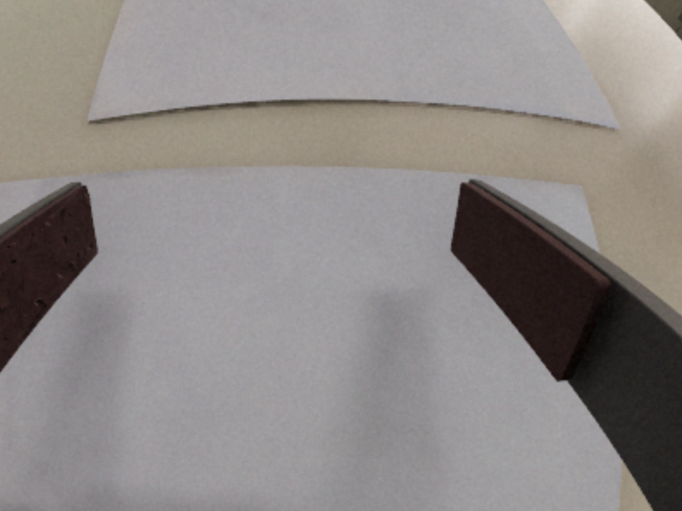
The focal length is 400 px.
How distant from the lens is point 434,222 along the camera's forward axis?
15.2 cm

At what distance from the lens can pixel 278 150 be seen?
0.157 metres

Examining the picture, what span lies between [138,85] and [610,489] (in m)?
0.277

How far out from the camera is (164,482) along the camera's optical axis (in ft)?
0.346

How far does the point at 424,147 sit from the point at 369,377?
99 mm

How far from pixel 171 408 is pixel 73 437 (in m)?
0.039

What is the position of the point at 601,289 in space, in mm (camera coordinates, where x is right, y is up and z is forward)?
(40, -5, 52)

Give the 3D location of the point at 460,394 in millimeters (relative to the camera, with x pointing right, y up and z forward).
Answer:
(43, -47, 130)

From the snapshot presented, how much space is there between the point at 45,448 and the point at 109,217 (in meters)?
0.090

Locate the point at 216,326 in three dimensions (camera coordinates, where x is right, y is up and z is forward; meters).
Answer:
(-0.041, -0.023, 0.127)

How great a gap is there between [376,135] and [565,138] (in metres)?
0.108

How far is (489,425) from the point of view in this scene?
0.128m

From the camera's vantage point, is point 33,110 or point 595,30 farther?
point 595,30

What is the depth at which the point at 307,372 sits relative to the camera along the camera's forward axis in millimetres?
126

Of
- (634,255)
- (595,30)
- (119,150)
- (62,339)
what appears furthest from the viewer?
(595,30)

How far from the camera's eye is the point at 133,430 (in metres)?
0.109

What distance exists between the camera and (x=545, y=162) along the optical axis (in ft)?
0.581

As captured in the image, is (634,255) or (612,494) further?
(634,255)

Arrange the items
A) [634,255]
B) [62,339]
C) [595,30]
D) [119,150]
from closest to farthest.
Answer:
[62,339] → [119,150] → [634,255] → [595,30]

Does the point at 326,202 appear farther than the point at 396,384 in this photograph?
Yes

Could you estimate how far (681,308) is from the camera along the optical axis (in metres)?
0.164

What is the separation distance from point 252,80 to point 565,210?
154 mm

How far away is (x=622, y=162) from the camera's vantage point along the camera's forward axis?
19.0 centimetres
